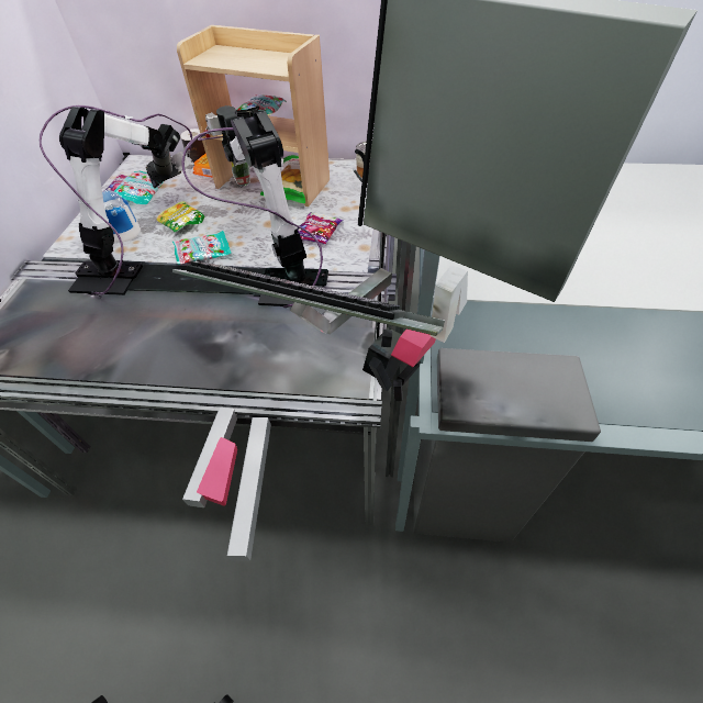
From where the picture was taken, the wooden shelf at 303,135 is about 1.45 m away.
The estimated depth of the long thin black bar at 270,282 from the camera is 0.72 m.
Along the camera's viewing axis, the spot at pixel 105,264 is 1.37 m out.
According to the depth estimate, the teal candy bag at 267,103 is 1.50 m from the camera.
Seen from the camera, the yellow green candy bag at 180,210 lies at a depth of 1.60 m.
